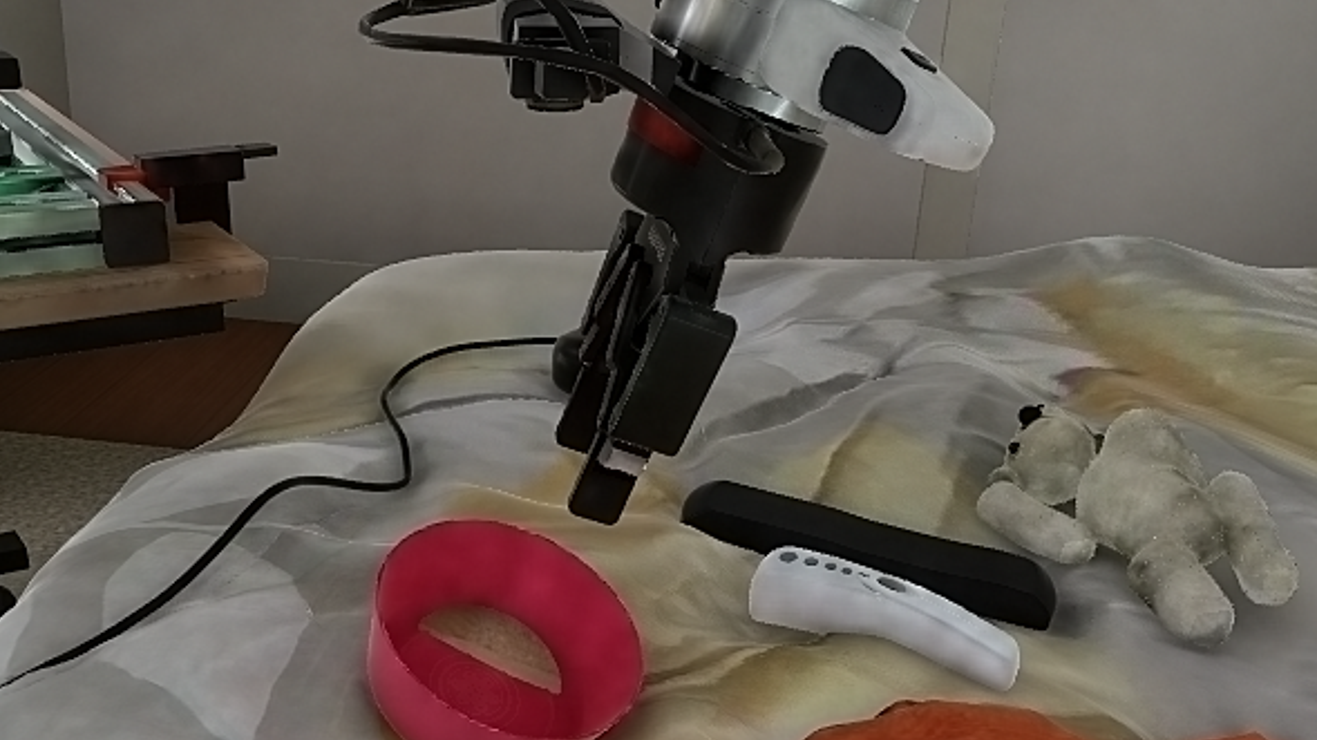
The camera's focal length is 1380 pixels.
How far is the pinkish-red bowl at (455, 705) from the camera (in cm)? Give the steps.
Actual span ~ 11.8 cm
Opposite edges: (371, 636), (643, 668)
Span in the image = sqrt((643 - 371)**2 + (668 - 636)**2) = 274 px
Distance from the camera = focal length * actual span / span in the image = 1380 * 11.8 / 274 = 59.4 cm
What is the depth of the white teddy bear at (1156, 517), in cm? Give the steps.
Actual span ~ 18.6 cm
Opposite edges: (1015, 436), (1289, 594)
Span in the image = sqrt((1289 - 1015)**2 + (594 - 436)**2) = 316 px
Distance from the camera = focal length * actual span / span in the image = 1380 * 18.6 / 316 = 81.2 cm
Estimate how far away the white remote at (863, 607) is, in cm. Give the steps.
Actual span ~ 13.1 cm
Opposite edges: (754, 576), (1019, 653)
Span in the image = sqrt((1019 - 754)**2 + (653 - 576)**2) = 276 px
Distance from the camera = focal length * actual span / span in the image = 1380 * 13.1 / 276 = 65.5 cm
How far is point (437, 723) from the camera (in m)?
0.537
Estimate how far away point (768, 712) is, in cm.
61.2
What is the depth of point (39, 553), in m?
2.121
